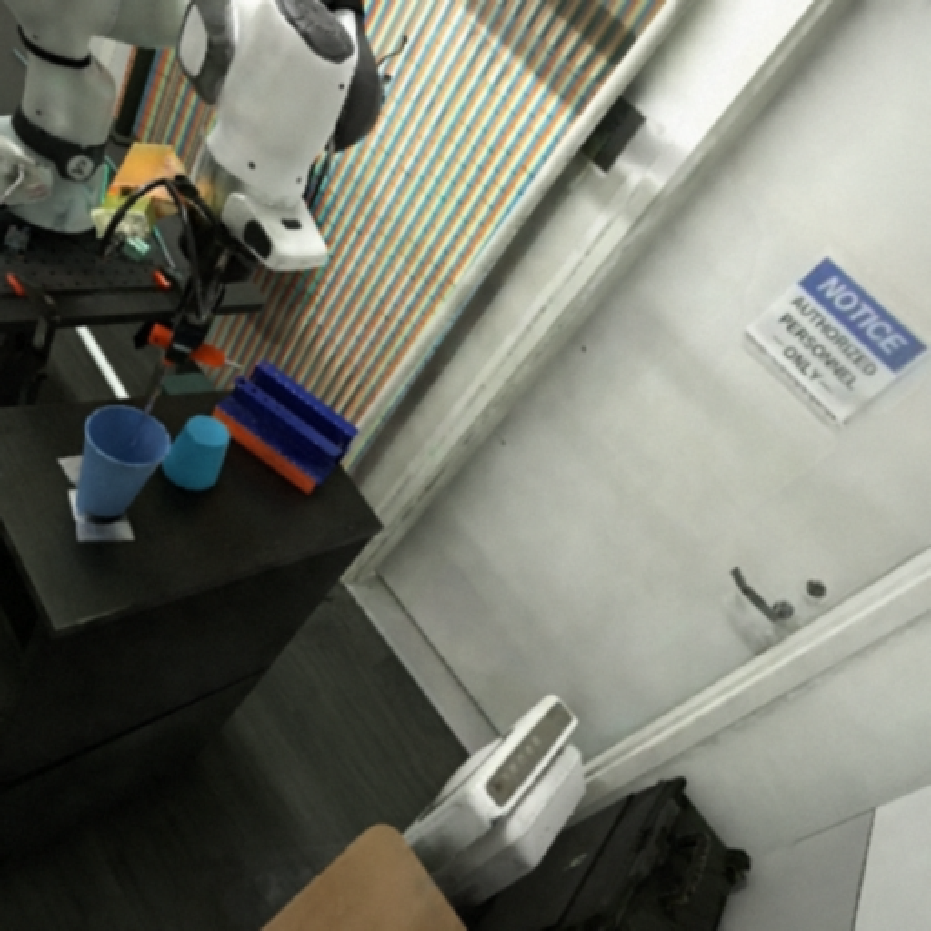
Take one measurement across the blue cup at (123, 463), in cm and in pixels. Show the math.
Physical size ≈ 13.4 cm
Edge pixels: (117, 516), (131, 407)
Size in pixels = √((131 - 117)² + (516 - 407)²) = 110 px
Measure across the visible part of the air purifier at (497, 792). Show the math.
Physical size ≈ 28.1 cm
Edge pixels: (470, 758), (545, 852)
Size in pixels = √((545 - 470)² + (852 - 758)²) = 120 px
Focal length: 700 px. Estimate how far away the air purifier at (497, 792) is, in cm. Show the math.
Distance from the camera = focal length × physical size / size in pixels = 700 × 28.1 / 120 = 163.9 cm
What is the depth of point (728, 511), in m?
1.652
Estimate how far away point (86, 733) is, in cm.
107.7
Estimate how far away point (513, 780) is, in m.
1.578
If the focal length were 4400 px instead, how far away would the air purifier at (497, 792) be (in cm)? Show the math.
Distance from the camera = focal length × physical size / size in pixels = 4400 × 28.1 / 120 = 1030.3 cm
